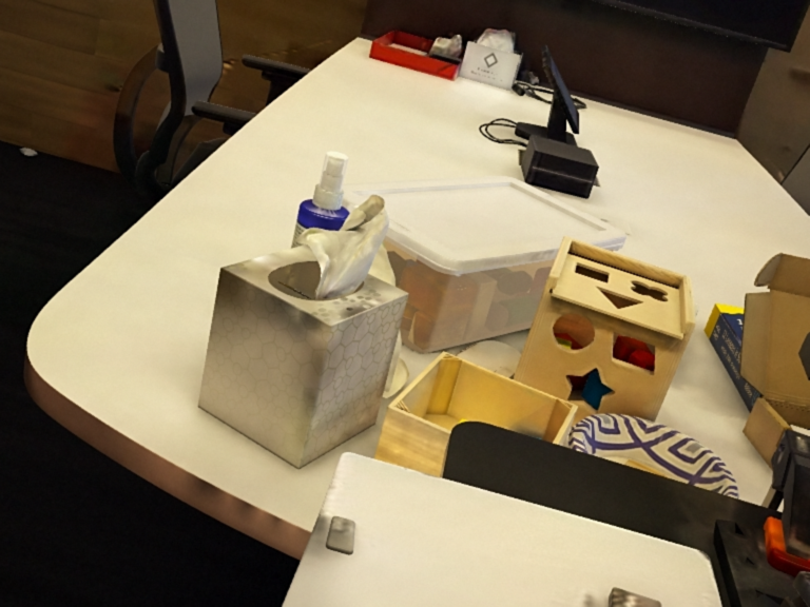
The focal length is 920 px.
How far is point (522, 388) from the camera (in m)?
0.820
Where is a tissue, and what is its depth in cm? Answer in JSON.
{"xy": [345, 245], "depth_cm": 73.2}
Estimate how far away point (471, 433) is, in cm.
55.2
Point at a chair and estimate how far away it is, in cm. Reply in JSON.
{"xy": [191, 86], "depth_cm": 229.3}
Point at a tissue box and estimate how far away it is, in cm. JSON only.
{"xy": [285, 368], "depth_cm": 71.1}
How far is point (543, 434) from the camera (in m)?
0.826
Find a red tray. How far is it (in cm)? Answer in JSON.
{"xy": [442, 70], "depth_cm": 249.4}
